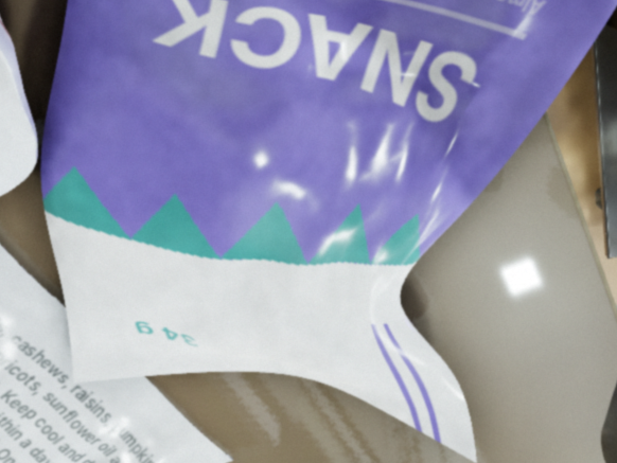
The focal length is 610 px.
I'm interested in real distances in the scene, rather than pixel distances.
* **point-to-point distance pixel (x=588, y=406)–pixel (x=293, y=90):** 0.098 metres.
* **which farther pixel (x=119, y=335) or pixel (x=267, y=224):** Pixel (x=119, y=335).
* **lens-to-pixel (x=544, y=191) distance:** 0.104 metres.
